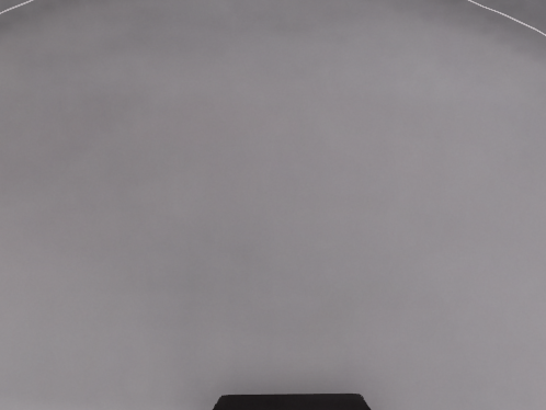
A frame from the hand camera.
the spot at column 4, row 286 depth estimate: 114 mm
depth of the spot at column 231, row 238: 113 mm
the spot at column 396, row 246 camera distance: 113 mm
the spot at column 474, row 382 distance from viewpoint: 114 mm
